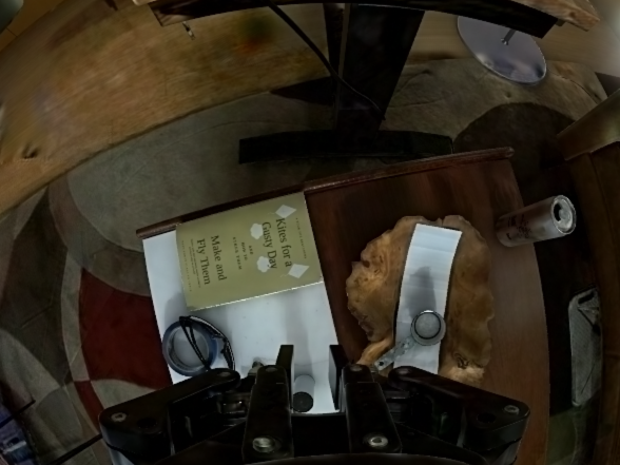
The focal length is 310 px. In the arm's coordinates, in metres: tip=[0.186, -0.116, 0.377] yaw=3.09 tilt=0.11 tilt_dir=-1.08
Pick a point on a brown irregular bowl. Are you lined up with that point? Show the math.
Brown irregular bowl: at (463, 291)
Where the gripper would land: (317, 309)
Error right in the image ≈ 0.232 m
Error up in the image ≈ 0.025 m
Image right, in the arm's axes = (cos(yaw), sin(yaw)) = (cos(3.09), sin(3.09)) = (-0.999, 0.052)
Image up, in the arm's axes = (-sin(yaw), cos(yaw)) = (-0.052, -0.999)
Move = error right × image right + error up × image up = 0.232 × (-0.999, 0.052) + 0.025 × (-0.052, -0.999) = (-0.233, -0.013) m
New position = tip + move = (0.186, -0.116) + (-0.233, -0.013) = (-0.047, -0.129) m
Length of the move = √((-0.233)² + (-0.013)²) = 0.233 m
Lined up (within 0.02 m)? 0.233 ≥ 0.02, so no
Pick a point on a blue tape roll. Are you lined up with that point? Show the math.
Blue tape roll: at (200, 369)
Where the gripper would land: (317, 309)
Error right in the image ≈ -0.183 m
Error up in the image ≈ -0.101 m
Image right, in the arm's axes = (cos(yaw), sin(yaw)) = (cos(3.09), sin(3.09)) = (-0.999, 0.052)
Image up, in the arm's axes = (-sin(yaw), cos(yaw)) = (-0.052, -0.999)
Move = error right × image right + error up × image up = -0.183 × (-0.999, 0.052) + (-0.101) × (-0.052, -0.999) = (0.188, 0.091) m
New position = tip + move = (0.186, -0.116) + (0.188, 0.091) = (0.374, -0.025) m
Length of the move = √(0.188² + 0.091²) = 0.209 m
Lined up (within 0.02 m)? 0.209 ≥ 0.02, so no
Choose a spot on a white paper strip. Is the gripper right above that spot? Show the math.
White paper strip: at (422, 256)
Where the gripper would land: (317, 309)
Error right in the image ≈ 0.159 m
Error up in the image ≈ 0.079 m
Image right, in the arm's axes = (cos(yaw), sin(yaw)) = (cos(3.09), sin(3.09)) = (-0.999, 0.052)
Image up, in the arm's axes = (-sin(yaw), cos(yaw)) = (-0.052, -0.999)
Move = error right × image right + error up × image up = 0.159 × (-0.999, 0.052) + 0.079 × (-0.052, -0.999) = (-0.163, -0.071) m
New position = tip + move = (0.186, -0.116) + (-0.163, -0.071) = (0.023, -0.187) m
Length of the move = √((-0.163)² + (-0.071)²) = 0.178 m
Lined up (within 0.02 m)? 0.178 ≥ 0.02, so no
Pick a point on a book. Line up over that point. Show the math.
Book: at (273, 249)
Where the gripper would land: (317, 309)
Error right in the image ≈ -0.064 m
Error up in the image ≈ 0.089 m
Image right, in the arm's axes = (cos(yaw), sin(yaw)) = (cos(3.09), sin(3.09)) = (-0.999, 0.052)
Image up, in the arm's axes = (-sin(yaw), cos(yaw)) = (-0.052, -0.999)
Move = error right × image right + error up × image up = -0.064 × (-0.999, 0.052) + 0.089 × (-0.052, -0.999) = (0.059, -0.092) m
New position = tip + move = (0.186, -0.116) + (0.059, -0.092) = (0.245, -0.208) m
Length of the move = √(0.059² + (-0.092)²) = 0.109 m
Lined up before the move (within 0.02 m)? 0.109 ≥ 0.02, so no
